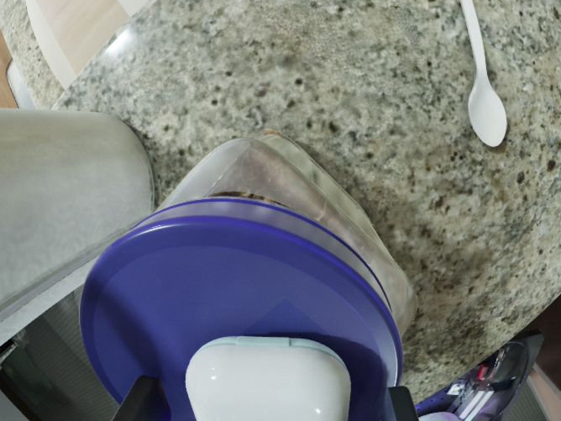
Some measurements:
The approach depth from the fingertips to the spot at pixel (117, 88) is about 6.8 inches.
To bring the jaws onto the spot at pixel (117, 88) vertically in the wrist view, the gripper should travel 4.7 inches up.
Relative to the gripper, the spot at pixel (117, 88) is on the left.
